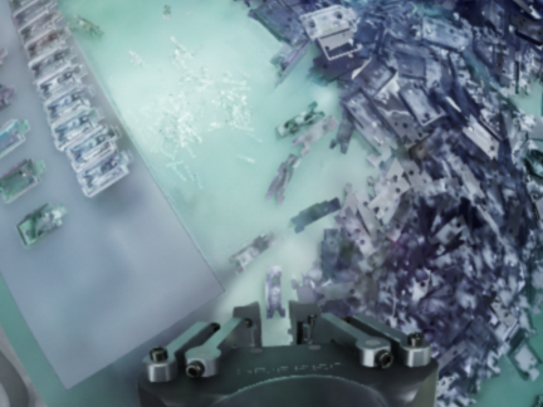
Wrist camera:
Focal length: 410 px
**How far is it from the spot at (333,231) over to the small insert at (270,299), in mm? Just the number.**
56

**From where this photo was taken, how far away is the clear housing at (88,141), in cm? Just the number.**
24.6

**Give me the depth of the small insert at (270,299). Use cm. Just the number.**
24.3

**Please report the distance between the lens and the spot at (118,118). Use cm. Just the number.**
25.7

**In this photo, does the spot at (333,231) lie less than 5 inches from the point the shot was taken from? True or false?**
False.

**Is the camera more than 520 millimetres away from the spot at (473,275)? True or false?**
False.

